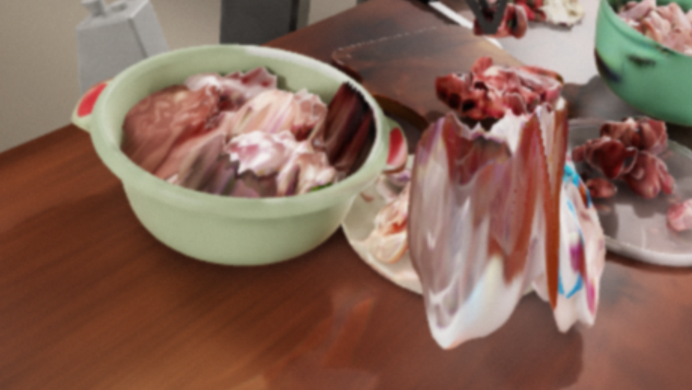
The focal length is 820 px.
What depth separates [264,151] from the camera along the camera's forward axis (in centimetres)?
79.3

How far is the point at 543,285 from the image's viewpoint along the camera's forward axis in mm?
806

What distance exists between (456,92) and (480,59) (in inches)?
4.29

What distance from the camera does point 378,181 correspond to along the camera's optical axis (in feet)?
3.073

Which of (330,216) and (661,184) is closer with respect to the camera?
(330,216)

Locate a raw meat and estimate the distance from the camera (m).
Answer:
[297, 116], 0.823 m

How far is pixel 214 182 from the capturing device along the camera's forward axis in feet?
2.552

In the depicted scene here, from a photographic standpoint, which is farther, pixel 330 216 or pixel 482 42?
pixel 482 42

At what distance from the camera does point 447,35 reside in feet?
3.994

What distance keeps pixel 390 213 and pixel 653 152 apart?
39.5 centimetres

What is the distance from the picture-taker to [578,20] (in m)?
1.367

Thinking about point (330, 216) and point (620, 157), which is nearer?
point (330, 216)

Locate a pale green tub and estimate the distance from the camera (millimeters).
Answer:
[319, 219], 777 millimeters

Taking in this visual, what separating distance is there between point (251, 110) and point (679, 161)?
0.580 m

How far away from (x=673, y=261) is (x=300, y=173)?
429 millimetres

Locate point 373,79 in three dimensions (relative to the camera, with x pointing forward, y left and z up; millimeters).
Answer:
(1085, -36, 153)

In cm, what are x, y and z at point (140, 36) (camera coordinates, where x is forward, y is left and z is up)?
(139.5, 33.9, 26.2)

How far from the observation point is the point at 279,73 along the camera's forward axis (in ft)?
3.045

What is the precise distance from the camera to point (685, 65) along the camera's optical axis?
3.363 feet
